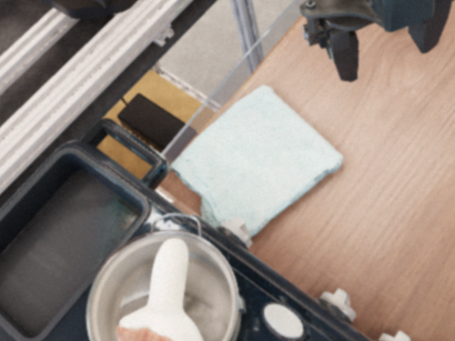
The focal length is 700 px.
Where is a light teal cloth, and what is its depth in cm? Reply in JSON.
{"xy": [246, 177], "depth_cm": 57.2}
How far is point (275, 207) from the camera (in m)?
0.55
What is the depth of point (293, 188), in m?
0.56
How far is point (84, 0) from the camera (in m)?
0.69
